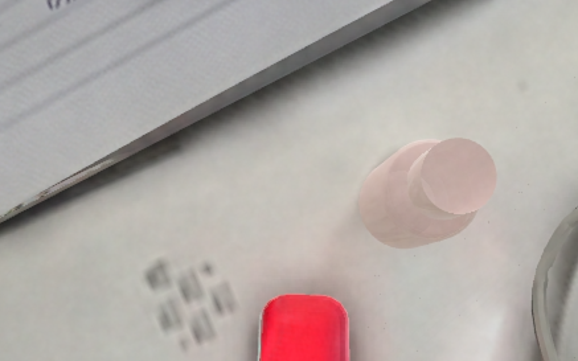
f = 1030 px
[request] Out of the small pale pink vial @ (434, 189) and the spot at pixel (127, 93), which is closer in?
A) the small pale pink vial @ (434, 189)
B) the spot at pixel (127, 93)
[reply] A) the small pale pink vial @ (434, 189)
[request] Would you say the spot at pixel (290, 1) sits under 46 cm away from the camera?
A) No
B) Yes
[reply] B) Yes
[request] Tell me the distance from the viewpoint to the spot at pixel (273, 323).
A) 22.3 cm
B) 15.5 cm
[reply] A) 22.3 cm
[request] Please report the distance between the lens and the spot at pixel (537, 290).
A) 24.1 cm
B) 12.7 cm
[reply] A) 24.1 cm
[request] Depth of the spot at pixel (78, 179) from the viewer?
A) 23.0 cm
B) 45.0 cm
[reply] A) 23.0 cm
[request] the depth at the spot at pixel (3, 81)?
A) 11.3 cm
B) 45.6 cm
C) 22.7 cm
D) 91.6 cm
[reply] C) 22.7 cm
